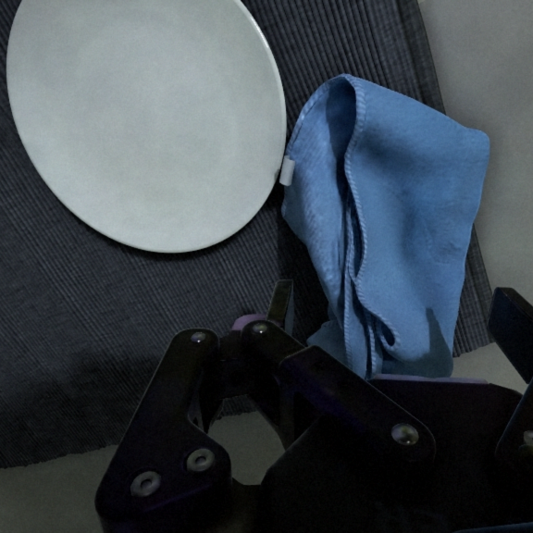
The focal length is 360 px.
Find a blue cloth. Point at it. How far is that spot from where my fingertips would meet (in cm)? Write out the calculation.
Where the fingertips would meet: at (386, 288), depth ≈ 17.0 cm
Blue cloth: at (384, 232), depth ≈ 17.7 cm
Ahead = object depth - fingertip depth = 17.7 - 17.0 = 0.7 cm
Right of the fingertips ≈ 0.1 cm
Down from the fingertips ≈ -2.7 cm
Straight-line distance = √(ahead² + right² + down²) = √(0.7² + 0.1² + (-2.7)²) = 2.8 cm
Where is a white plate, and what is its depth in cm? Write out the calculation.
Position in the image: (137, 167)
Edge pixels: (15, 126), (286, 126)
Apparent size = 286 - 15 = 271 px
Physical size ≈ 13.9 cm
Distance = focal length · physical size / apparent size = 360 · 13.9 / 271 = 18.5 cm
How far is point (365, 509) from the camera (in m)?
0.064
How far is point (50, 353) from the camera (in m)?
0.255
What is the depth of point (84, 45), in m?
0.172
